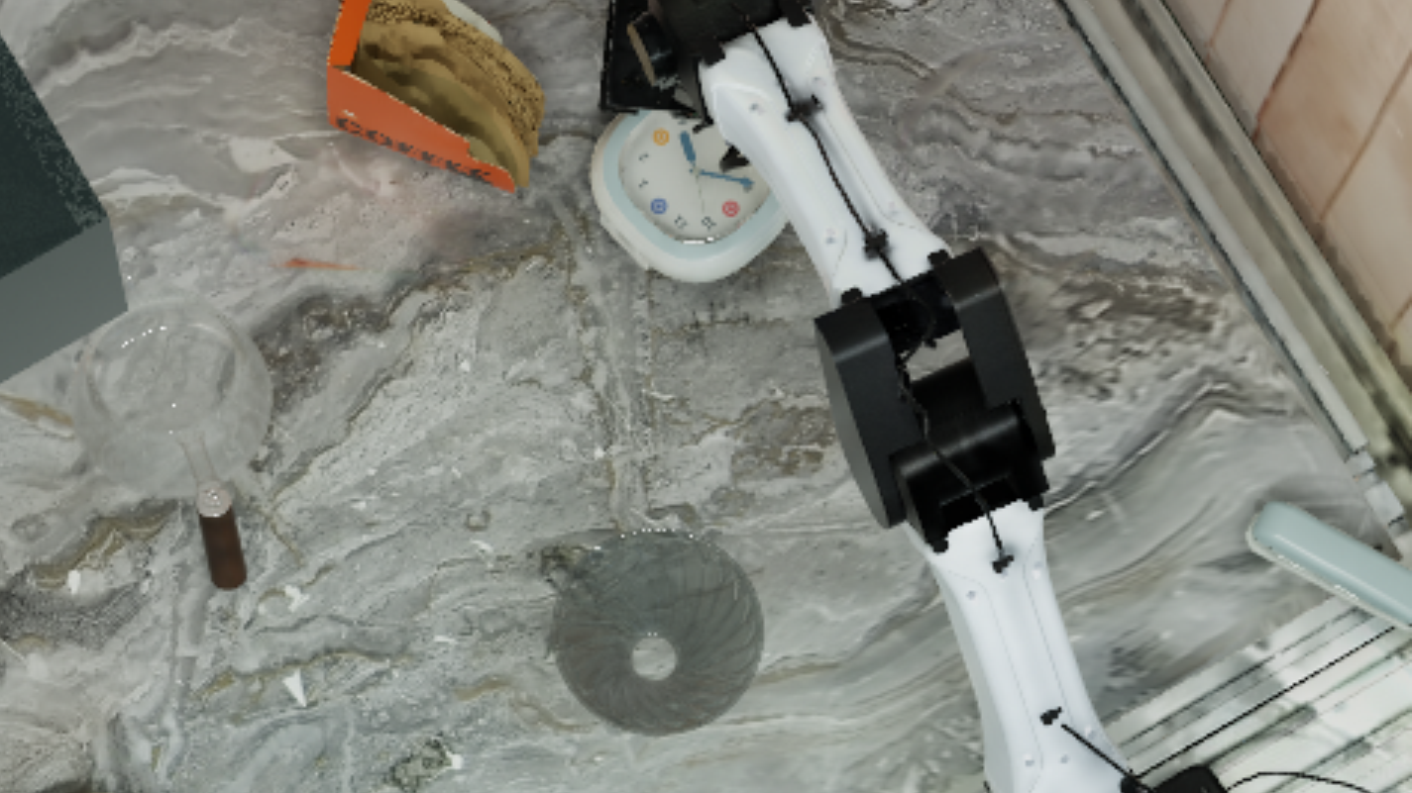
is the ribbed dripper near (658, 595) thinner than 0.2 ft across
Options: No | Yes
No
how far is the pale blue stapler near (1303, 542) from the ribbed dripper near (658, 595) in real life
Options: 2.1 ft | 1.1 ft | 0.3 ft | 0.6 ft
1.1 ft
